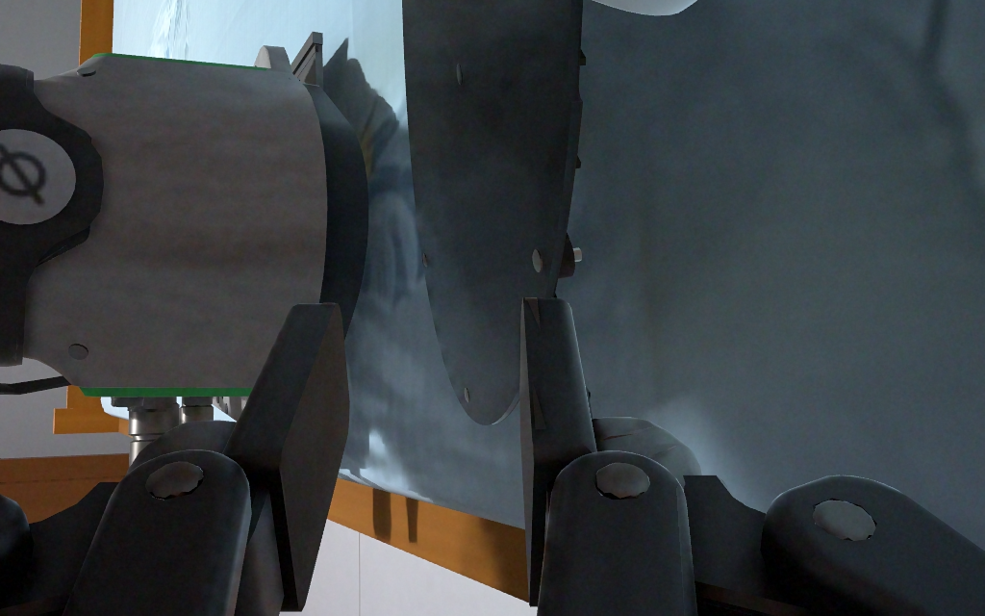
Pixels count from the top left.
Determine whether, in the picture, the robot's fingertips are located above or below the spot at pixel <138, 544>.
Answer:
above
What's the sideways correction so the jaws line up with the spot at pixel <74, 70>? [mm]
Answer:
left 164 millimeters
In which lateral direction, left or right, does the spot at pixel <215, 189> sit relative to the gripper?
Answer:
left
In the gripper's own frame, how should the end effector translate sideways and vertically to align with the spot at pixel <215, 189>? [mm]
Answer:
left 97 millimeters, then down 44 millimeters
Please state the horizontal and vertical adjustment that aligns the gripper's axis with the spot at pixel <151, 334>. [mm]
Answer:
left 125 millimeters, then down 97 millimeters
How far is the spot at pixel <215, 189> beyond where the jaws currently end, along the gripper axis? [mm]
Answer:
204 millimeters
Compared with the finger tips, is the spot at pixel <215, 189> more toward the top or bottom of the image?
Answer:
top
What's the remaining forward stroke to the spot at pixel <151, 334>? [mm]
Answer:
185 millimeters
